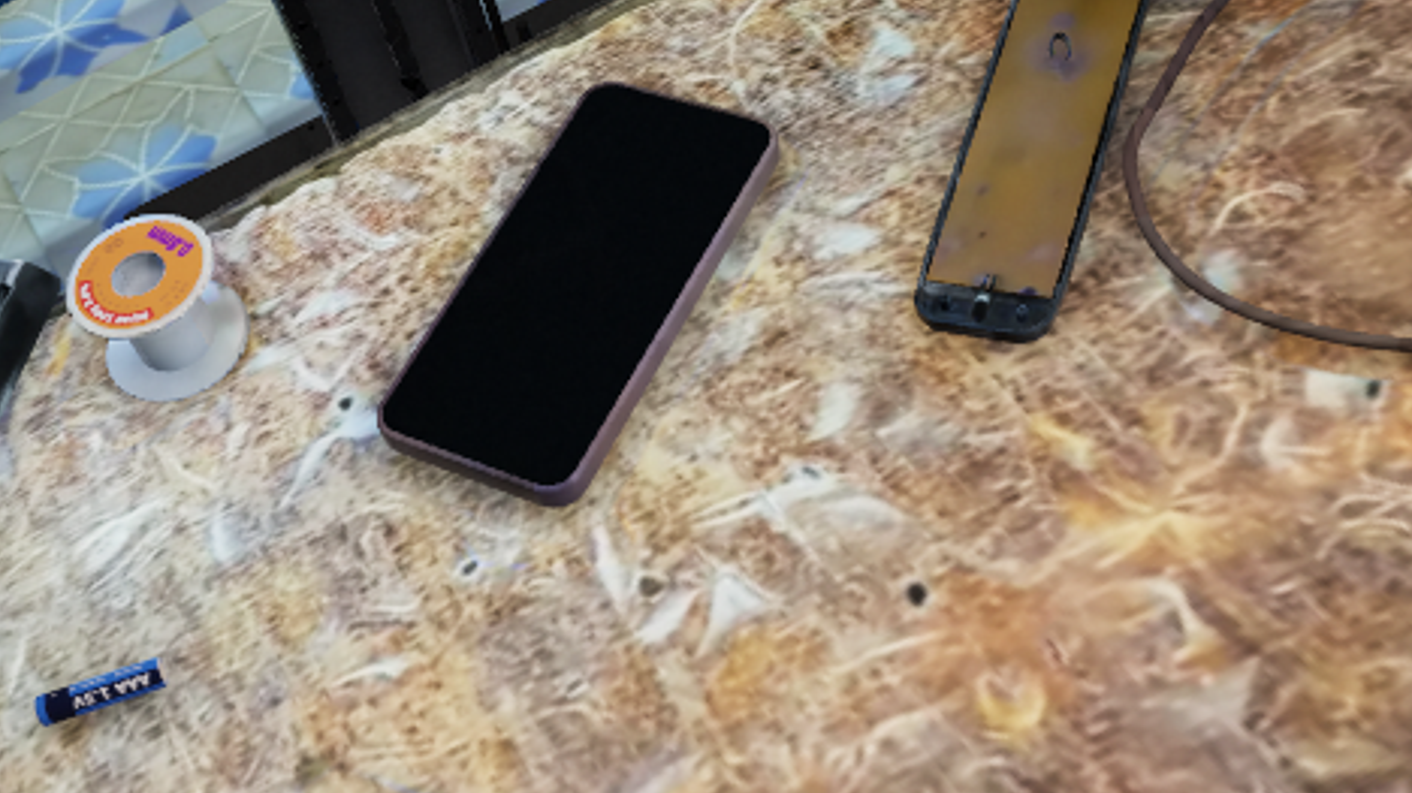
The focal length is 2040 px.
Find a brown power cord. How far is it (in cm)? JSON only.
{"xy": [1322, 330], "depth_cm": 60.3}
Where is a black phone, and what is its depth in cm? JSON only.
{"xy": [511, 342], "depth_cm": 67.6}
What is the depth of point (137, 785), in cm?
62.9
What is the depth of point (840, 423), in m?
0.64
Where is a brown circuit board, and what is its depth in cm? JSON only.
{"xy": [1036, 137], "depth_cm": 67.3}
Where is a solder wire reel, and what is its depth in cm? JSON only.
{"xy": [200, 330], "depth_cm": 71.4}
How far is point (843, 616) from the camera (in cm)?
60.1
